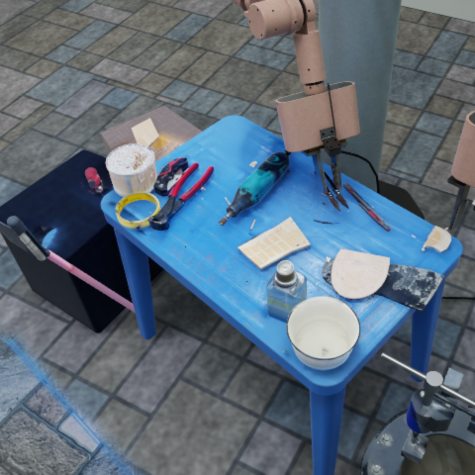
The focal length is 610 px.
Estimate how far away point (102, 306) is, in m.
1.58
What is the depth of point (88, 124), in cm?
223.9
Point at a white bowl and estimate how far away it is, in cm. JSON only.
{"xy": [320, 331], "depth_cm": 103.3}
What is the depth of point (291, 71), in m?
2.45
